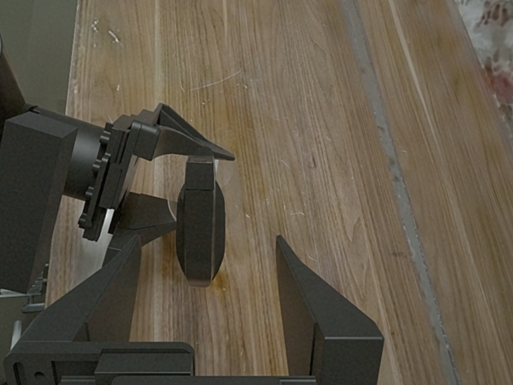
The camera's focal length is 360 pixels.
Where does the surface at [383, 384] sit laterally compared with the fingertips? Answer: 19.7 centimeters right.
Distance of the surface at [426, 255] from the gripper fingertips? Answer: 42.8 centimeters.
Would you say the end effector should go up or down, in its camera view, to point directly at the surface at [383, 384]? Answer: Down.
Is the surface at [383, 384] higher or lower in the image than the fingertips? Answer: Lower.
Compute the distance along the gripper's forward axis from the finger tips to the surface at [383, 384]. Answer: 14.9 centimeters.
